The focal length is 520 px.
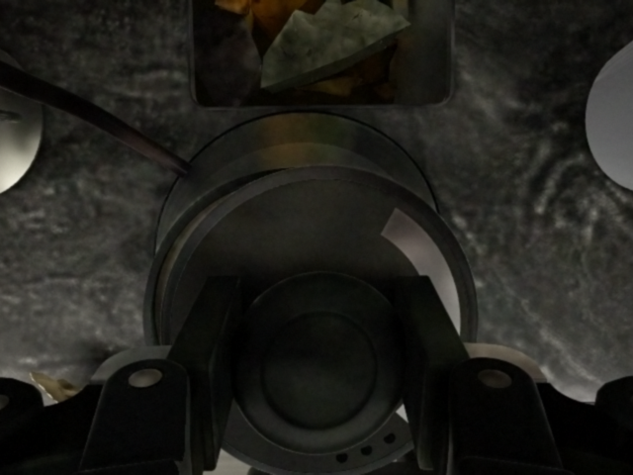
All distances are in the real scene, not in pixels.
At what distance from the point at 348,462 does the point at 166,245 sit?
7.5cm

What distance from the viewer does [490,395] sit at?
0.225 ft

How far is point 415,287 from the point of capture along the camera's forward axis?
0.354 ft

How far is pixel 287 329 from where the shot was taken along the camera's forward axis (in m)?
0.100

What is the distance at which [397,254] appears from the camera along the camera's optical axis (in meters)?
0.124

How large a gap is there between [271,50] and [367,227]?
374 mm

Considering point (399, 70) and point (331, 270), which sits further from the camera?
point (399, 70)

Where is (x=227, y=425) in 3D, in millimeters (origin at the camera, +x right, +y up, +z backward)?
(-22, -47, -129)

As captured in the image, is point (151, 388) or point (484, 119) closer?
point (151, 388)

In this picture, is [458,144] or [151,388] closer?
[151,388]

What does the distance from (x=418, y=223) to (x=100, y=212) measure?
228 millimetres

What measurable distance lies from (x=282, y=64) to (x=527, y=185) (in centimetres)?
24.8

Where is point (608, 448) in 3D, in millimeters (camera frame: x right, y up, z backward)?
(37, -27, -66)

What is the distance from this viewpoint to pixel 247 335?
0.328 ft

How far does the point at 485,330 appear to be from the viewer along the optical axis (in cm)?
30.8

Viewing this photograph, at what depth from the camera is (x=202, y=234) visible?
0.413 ft

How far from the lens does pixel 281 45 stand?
452 millimetres
